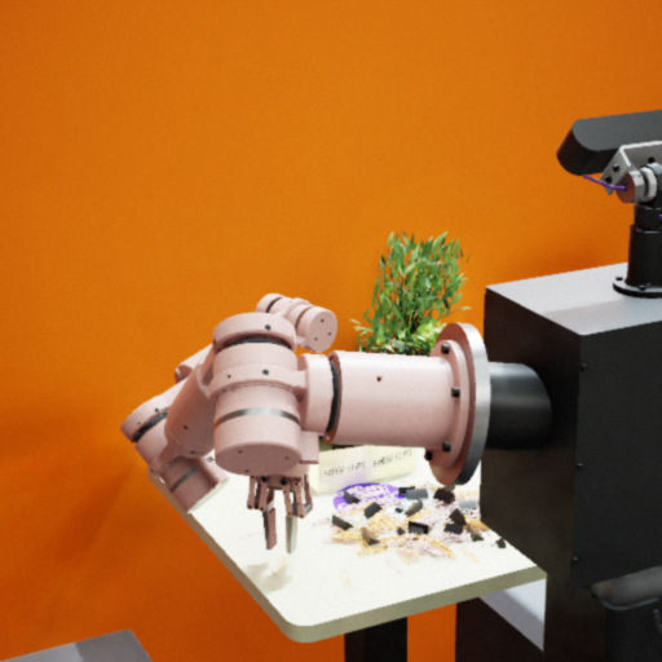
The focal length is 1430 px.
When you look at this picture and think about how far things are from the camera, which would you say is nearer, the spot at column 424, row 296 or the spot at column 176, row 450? The spot at column 176, row 450.
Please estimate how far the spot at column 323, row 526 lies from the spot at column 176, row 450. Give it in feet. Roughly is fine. 2 ft.
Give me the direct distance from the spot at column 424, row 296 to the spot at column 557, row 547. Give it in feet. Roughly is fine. 3 ft.
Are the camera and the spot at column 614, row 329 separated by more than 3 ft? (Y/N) Y.
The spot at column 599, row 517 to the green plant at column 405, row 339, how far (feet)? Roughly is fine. 3 ft.
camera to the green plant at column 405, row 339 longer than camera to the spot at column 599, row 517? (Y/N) Y.
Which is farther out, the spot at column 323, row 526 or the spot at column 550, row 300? The spot at column 323, row 526.
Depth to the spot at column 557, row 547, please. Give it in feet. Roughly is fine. 5 ft.
